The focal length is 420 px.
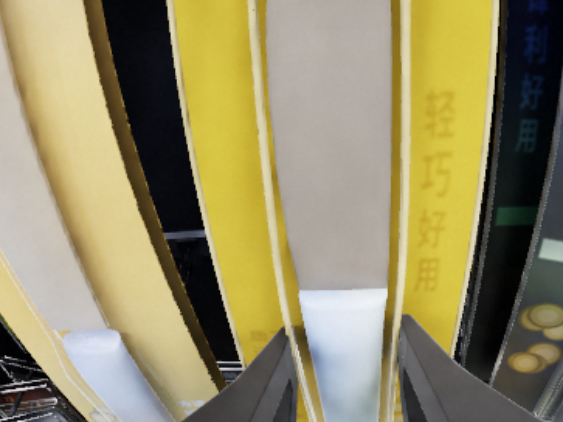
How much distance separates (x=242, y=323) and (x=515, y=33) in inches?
4.57

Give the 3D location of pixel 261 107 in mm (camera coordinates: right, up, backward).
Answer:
(-4, 20, -79)

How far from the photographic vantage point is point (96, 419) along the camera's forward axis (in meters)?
0.17

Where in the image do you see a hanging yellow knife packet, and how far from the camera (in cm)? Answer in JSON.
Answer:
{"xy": [140, 370], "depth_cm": 12.6}

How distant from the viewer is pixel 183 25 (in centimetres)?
7.8

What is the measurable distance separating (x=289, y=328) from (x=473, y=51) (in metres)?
0.08

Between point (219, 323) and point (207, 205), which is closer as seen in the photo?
point (207, 205)

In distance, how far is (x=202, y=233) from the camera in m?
0.51

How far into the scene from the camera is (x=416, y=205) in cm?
9.1

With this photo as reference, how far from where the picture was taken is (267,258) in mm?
103

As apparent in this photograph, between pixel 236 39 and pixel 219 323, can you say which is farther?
pixel 219 323

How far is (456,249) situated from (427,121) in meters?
0.03

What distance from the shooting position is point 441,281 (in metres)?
0.10

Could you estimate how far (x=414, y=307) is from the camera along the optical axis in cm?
10.6

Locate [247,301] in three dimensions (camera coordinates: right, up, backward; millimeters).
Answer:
(-9, -24, -111)

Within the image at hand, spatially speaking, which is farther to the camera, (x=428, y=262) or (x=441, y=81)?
(x=428, y=262)

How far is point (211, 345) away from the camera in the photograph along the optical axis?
693mm
